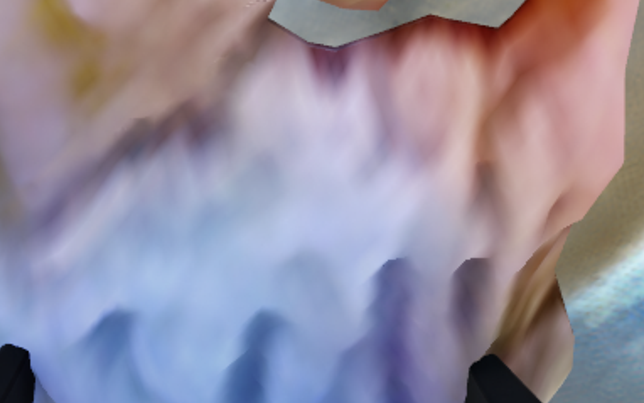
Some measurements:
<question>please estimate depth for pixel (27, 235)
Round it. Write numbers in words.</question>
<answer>Nine centimetres</answer>
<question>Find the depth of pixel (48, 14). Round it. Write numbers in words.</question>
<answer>Eight centimetres</answer>
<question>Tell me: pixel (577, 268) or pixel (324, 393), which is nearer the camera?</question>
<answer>Pixel (324, 393)</answer>
